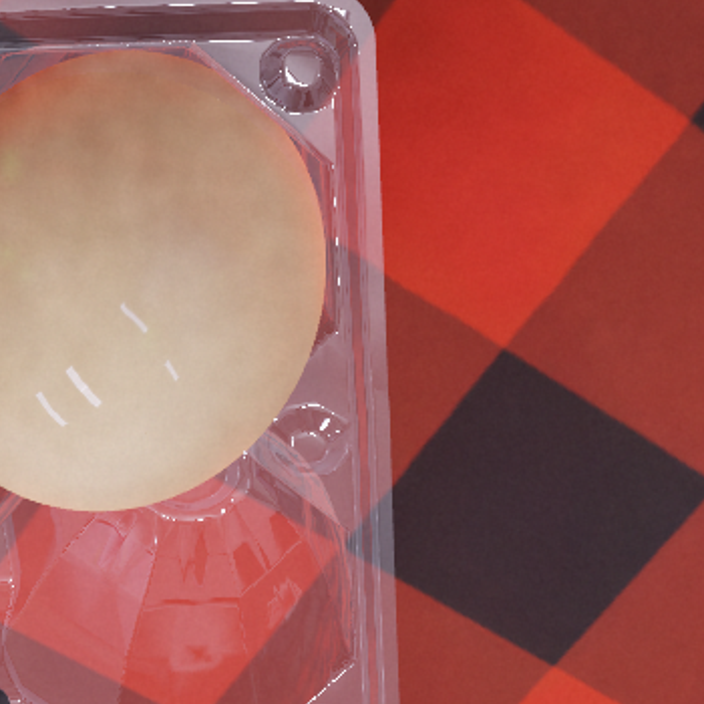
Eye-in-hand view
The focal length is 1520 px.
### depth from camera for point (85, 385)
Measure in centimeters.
13.8

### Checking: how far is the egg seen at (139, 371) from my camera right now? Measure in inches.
5.5

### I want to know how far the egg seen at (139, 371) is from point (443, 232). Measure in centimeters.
7.5

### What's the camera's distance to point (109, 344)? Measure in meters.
0.139

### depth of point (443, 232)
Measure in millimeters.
205

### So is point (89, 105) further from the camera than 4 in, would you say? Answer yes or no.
yes

